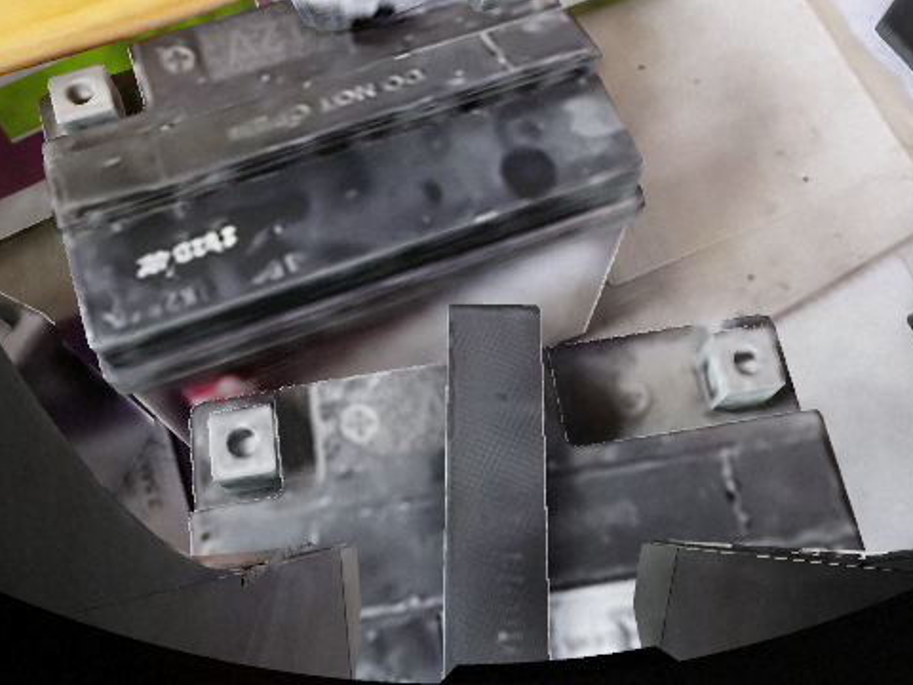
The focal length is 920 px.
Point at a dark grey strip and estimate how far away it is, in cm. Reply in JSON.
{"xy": [485, 436], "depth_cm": 15.3}
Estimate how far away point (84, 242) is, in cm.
17.3
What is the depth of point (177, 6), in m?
0.189
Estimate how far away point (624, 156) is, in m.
0.182
